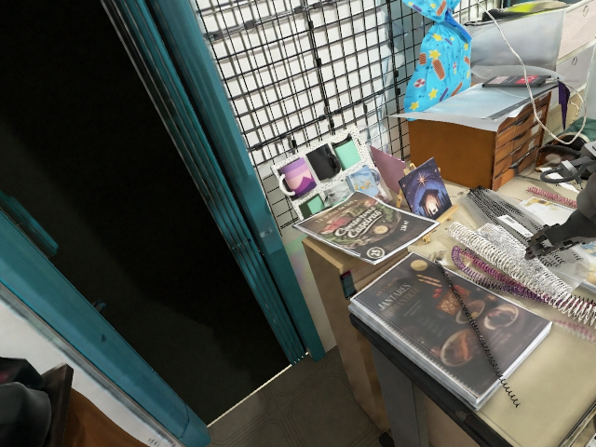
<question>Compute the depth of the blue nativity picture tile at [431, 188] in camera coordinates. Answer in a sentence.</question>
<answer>The blue nativity picture tile at [431, 188] sits 81.8 cm from the camera.</answer>
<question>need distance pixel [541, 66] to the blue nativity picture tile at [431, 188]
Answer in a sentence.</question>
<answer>In the real scene, pixel [541, 66] and the blue nativity picture tile at [431, 188] are separated by 53.8 cm, point to point.</answer>
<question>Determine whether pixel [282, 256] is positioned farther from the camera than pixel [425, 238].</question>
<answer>yes</answer>
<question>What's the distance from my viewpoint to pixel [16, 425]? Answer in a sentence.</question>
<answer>The range from the camera to pixel [16, 425] is 57.9 cm.</answer>
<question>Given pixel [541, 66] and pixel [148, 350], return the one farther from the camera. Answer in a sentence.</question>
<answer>As for pixel [541, 66] and pixel [148, 350], the farther away is pixel [148, 350].</answer>
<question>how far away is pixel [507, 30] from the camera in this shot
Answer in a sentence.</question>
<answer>The depth at pixel [507, 30] is 93.2 cm.</answer>
